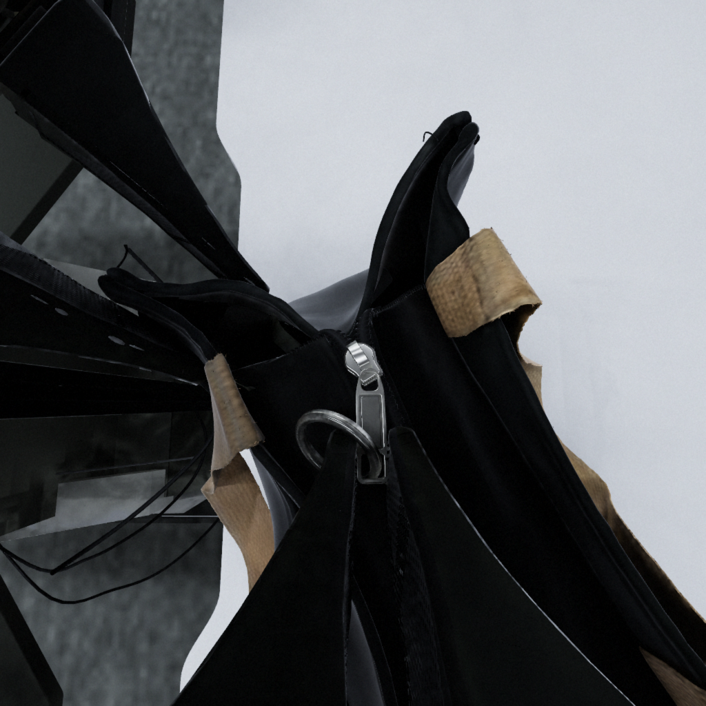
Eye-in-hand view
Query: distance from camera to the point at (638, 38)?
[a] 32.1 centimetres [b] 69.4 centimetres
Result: a
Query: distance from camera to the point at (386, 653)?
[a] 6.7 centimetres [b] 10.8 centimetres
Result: b
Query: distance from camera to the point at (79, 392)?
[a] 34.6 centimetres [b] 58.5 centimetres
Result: a
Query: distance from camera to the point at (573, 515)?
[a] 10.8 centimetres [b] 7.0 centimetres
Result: a
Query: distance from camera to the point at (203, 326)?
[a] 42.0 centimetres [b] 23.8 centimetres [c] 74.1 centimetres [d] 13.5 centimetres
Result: d
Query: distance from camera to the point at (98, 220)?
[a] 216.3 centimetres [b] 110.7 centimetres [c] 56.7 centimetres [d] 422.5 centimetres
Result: b
